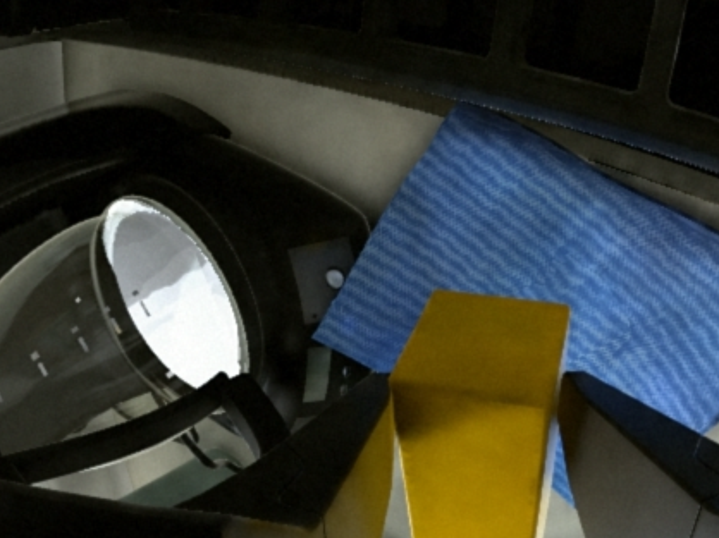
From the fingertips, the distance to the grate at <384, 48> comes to 14 cm.
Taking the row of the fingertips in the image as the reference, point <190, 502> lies below it.
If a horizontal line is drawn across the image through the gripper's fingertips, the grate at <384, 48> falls above it.
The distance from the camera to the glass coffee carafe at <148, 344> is 25 cm.
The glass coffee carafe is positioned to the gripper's left.
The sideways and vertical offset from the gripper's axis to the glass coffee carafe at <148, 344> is 13 cm left and 5 cm down.
